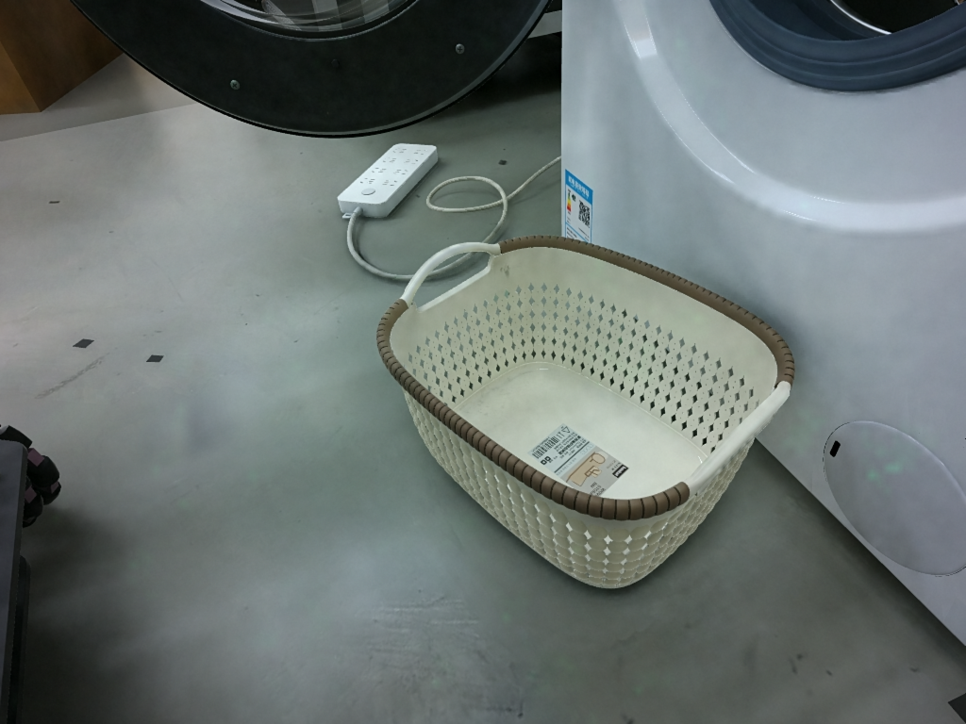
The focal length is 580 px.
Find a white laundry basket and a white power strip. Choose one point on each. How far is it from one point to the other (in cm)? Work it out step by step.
White laundry basket: pixel (598, 480), depth ≈ 52.8 cm
White power strip: pixel (370, 200), depth ≈ 93.7 cm
Gap in the image plane ≈ 46.4 cm
Depth gap = 93.7 - 52.8 = 40.9 cm
Straight-line distance = √(gap in the image plane² + depth gap²) = √(46.4² + 40.9²) = 61.9 cm
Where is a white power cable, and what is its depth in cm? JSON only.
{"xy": [534, 177], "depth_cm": 97.6}
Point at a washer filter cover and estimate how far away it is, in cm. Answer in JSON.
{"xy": [873, 481], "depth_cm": 40.5}
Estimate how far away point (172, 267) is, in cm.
88.4
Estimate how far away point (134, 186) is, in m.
1.12
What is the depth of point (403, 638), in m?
0.44
